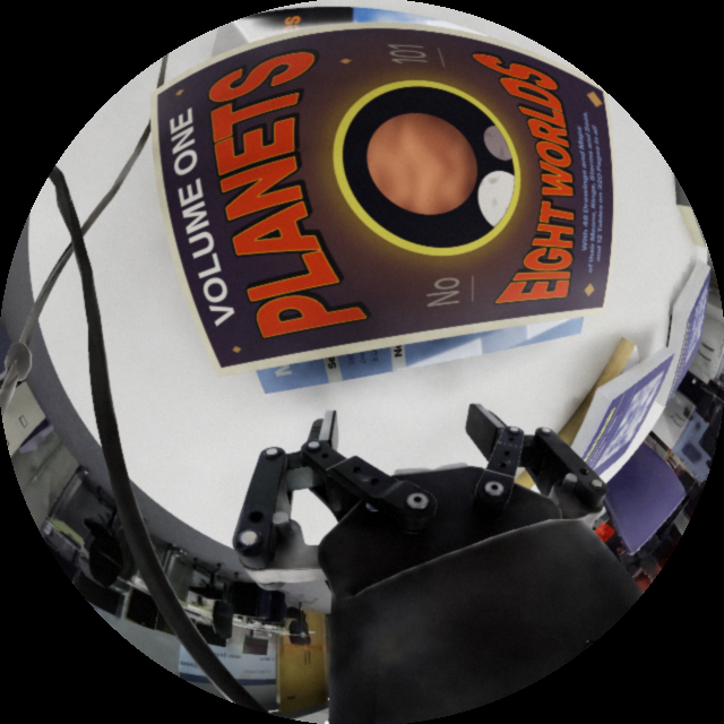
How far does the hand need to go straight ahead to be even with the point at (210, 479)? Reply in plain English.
About 0.3 inches.

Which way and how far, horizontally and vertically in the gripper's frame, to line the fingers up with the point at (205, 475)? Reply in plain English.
The in-plane displacement from the gripper axis to the point at (205, 475) amounts to 6.8 inches left and 2.9 inches down.

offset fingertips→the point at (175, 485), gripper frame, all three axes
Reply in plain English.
Move the gripper 8.9 inches left, 4.0 inches down and 0.3 inches forward.

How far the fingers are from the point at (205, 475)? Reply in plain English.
About 7.4 inches from the point at (205, 475).

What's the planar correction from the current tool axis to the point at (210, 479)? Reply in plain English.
To center the point at (210, 479) on the tool axis, the gripper moves 6.6 inches left and 3.1 inches down.

